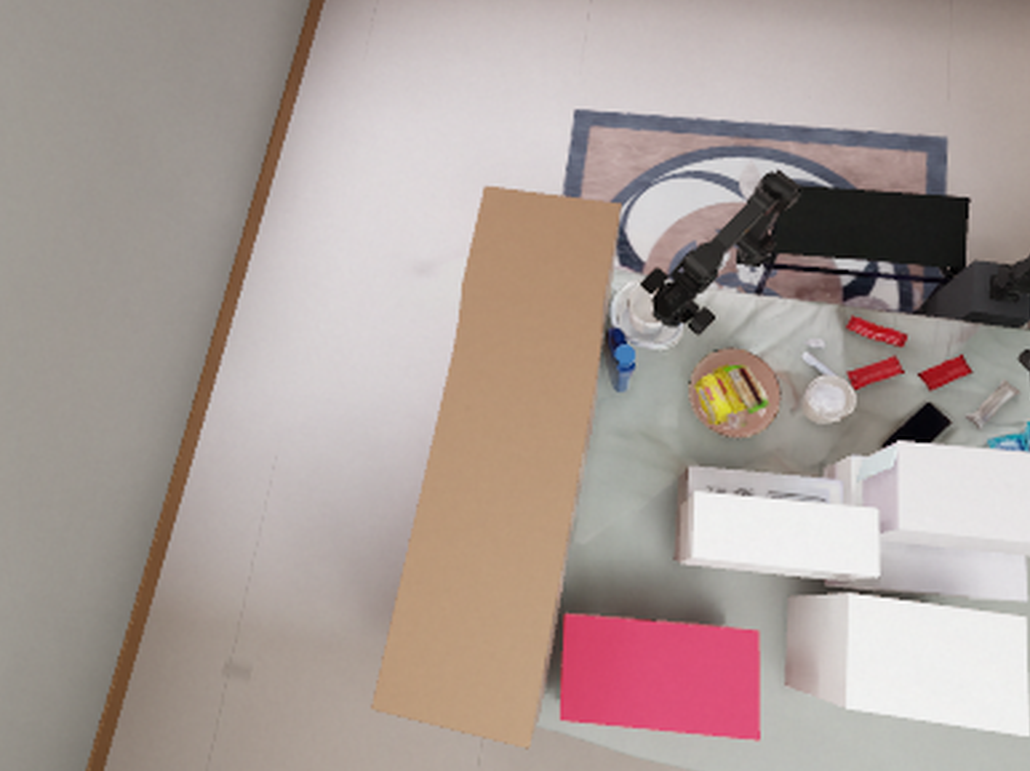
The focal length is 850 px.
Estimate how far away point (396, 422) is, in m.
2.750
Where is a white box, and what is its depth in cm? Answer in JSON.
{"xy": [825, 548], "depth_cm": 163.0}
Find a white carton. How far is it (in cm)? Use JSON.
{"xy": [967, 673], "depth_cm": 149.2}
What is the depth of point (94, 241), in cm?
211.8
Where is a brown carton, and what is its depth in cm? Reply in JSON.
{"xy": [519, 446], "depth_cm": 167.7}
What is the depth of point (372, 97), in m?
3.092
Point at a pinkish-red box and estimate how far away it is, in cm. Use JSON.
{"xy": [647, 657], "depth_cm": 165.6}
